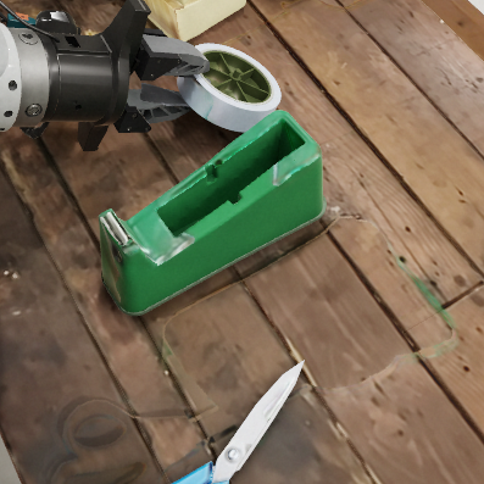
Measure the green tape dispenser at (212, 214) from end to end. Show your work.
Actual size ≈ 20.7 cm
Edges: (102, 280), (321, 150)
Apparent size = √((321 − 102)² + (280 − 150)²) = 255 px
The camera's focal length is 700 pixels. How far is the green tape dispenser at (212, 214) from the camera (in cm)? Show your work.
Depth = focal length × actual size ÷ apparent size = 700 × 20.7 ÷ 255 = 56.8 cm
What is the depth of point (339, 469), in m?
0.527
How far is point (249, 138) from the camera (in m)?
0.572
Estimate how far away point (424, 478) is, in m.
0.528
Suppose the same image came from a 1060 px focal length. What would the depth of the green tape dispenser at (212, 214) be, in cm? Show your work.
Depth = focal length × actual size ÷ apparent size = 1060 × 20.7 ÷ 255 = 86.0 cm
